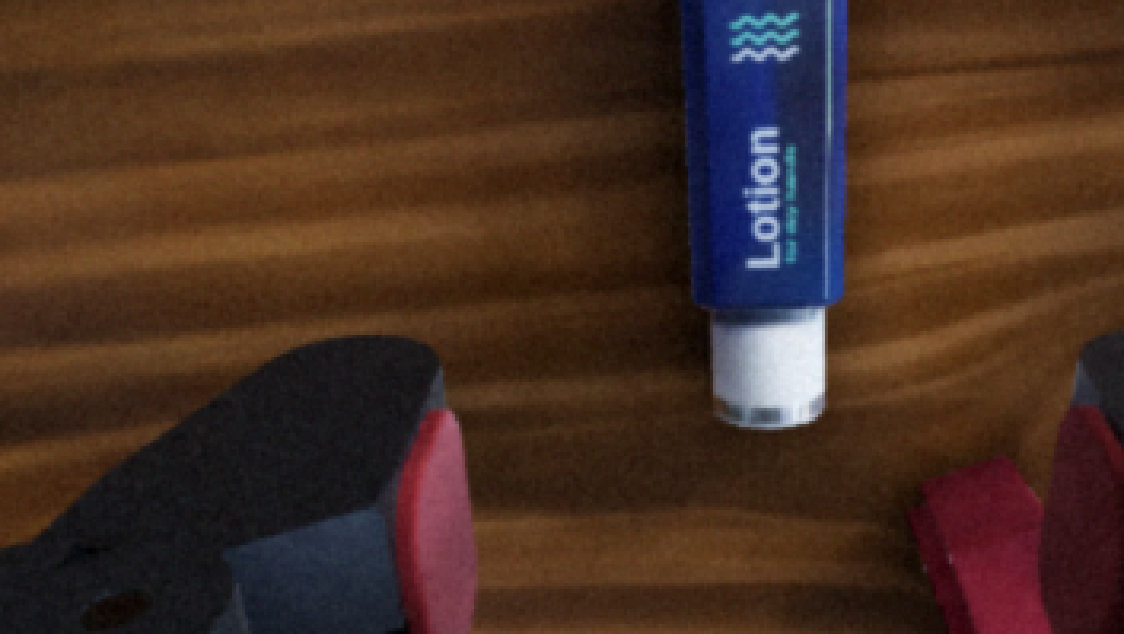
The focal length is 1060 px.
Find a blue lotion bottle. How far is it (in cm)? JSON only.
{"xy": [772, 202], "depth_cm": 18.0}
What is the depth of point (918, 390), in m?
0.21
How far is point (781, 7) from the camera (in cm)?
16.9
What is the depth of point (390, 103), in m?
0.20
